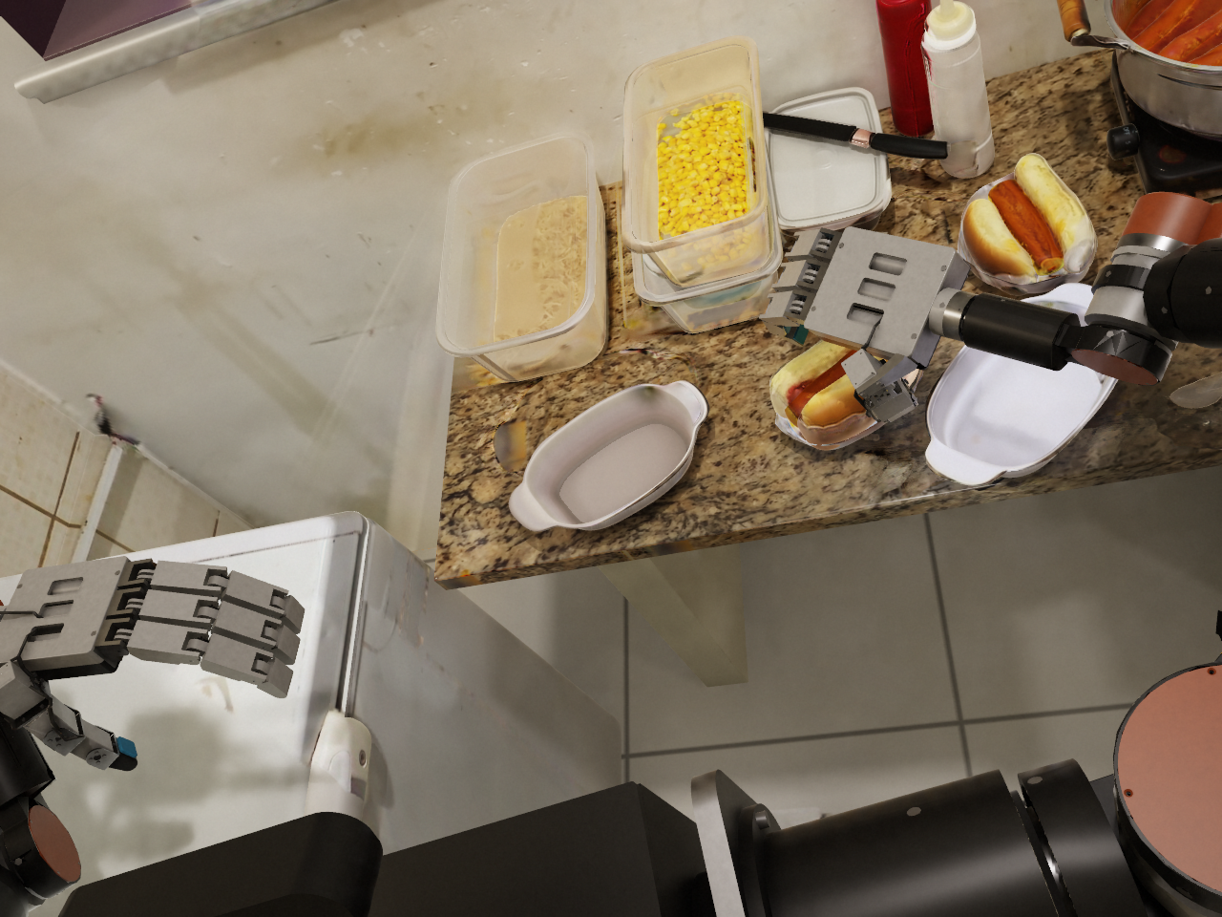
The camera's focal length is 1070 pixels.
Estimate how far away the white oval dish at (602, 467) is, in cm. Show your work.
Real size ≈ 24.2 cm
Opposite edges: (519, 522), (706, 398)
Apparent size = √((706 - 519)² + (522 - 398)²) = 224 px
Depth = focal length · real size / apparent size = 1070 · 24.2 / 224 = 115.6 cm
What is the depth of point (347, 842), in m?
0.448
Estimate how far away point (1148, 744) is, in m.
0.541
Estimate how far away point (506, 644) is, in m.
1.613
